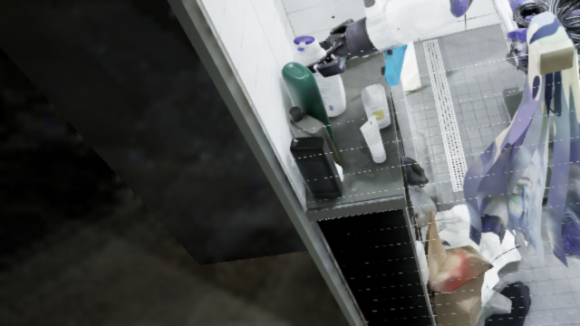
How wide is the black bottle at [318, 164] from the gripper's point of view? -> Approximately 7.3 centimeters
